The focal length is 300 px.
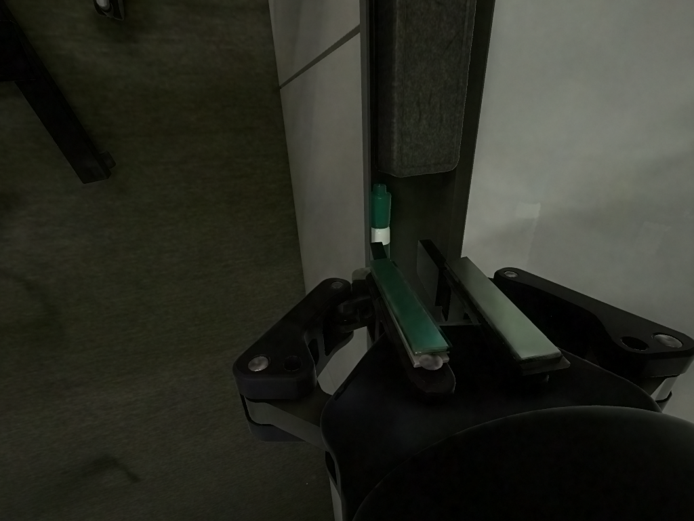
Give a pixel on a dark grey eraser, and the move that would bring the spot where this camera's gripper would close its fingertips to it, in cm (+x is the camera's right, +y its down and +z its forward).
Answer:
(417, 29), offset (0.6, -11.9, -1.8)

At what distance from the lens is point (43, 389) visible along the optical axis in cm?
106.7

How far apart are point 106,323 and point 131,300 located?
121 millimetres

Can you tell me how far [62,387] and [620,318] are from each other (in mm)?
1572

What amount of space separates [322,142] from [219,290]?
79.0 centimetres

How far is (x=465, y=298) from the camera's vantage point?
0.103 m

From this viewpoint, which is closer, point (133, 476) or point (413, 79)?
point (413, 79)

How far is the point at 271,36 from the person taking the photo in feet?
2.883

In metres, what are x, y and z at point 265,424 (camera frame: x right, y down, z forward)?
(-0.024, 0.048, 0.088)

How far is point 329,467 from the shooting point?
0.247ft

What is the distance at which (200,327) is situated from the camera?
46.25 inches

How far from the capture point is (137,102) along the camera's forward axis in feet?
2.743

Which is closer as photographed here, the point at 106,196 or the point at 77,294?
the point at 106,196

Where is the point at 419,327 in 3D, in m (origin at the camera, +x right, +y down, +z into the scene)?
(0.020, 0.019, 0.083)

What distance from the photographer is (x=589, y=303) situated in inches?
4.03

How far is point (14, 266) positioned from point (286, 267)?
81.6cm

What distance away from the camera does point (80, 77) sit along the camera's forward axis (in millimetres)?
778
